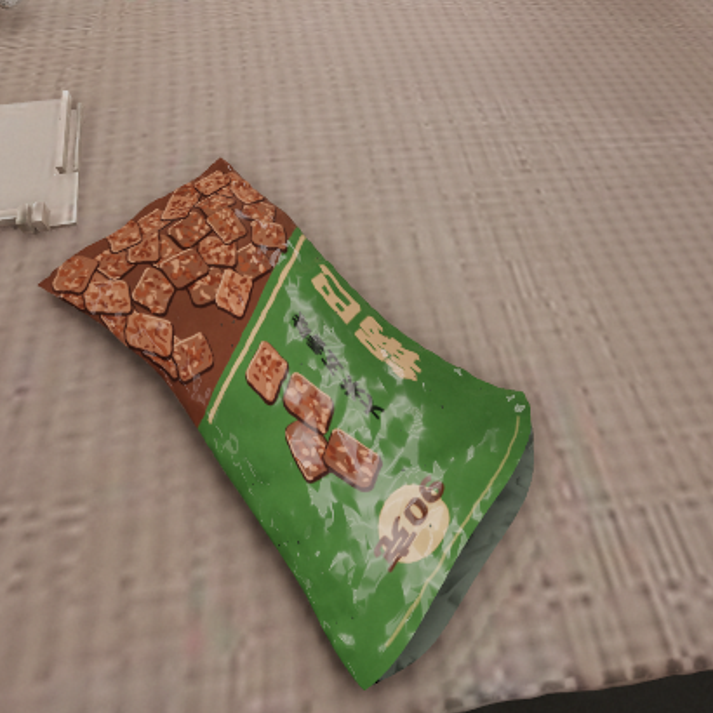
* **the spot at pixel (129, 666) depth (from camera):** 19.2 cm
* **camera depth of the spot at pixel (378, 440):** 20.5 cm
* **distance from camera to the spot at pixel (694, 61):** 33.5 cm
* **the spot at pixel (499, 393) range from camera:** 22.2 cm
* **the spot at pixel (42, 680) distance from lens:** 18.9 cm
